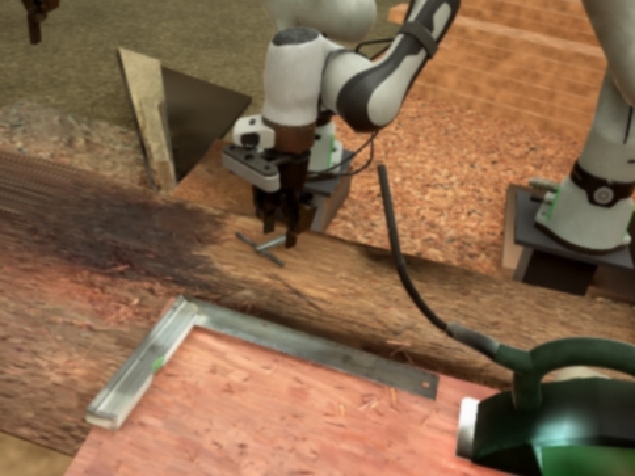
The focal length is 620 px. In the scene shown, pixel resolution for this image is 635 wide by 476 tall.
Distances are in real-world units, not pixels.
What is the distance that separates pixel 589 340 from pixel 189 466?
0.42 m

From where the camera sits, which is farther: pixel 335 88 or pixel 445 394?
pixel 335 88

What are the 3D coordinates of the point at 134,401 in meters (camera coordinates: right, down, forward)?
(-0.196, 0.176, 0.670)

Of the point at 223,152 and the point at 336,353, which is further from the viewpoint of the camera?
the point at 223,152

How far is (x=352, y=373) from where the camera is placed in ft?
2.47

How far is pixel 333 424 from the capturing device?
2.263ft

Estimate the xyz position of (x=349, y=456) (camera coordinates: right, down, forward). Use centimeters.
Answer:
(3.4, 23.0, 65.6)

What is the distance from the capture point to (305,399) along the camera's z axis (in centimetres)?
71.5

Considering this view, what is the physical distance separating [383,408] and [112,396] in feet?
0.98

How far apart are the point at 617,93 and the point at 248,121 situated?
67.2 centimetres

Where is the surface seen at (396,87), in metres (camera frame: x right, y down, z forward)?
(0.116, -0.222, 0.912)

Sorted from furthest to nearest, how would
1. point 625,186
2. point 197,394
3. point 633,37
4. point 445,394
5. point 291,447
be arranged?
point 625,186
point 633,37
point 445,394
point 197,394
point 291,447

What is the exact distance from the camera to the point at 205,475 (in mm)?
616

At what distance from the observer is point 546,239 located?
1.24 m

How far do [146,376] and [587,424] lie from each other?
46.2 centimetres

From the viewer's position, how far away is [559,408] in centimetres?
64.8

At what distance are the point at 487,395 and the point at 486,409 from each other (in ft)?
0.18

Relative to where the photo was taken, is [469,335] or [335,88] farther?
[335,88]

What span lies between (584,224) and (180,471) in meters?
0.90

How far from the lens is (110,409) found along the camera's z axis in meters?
0.65

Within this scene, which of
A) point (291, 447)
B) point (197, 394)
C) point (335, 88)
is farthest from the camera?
point (335, 88)

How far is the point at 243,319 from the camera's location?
802 mm

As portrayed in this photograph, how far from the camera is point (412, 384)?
0.75m
